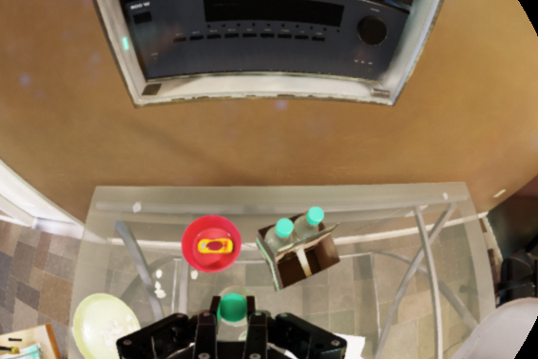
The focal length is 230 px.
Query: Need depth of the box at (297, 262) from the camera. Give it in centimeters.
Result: 45.2cm from the camera.
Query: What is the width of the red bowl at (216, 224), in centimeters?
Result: 12.1cm
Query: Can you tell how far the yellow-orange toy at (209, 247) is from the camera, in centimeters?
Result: Depth: 45.7cm.
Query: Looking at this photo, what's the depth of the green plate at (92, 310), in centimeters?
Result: Maybe 38.7cm.
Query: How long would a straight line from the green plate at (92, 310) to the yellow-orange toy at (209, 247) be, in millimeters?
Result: Best guess: 328mm.
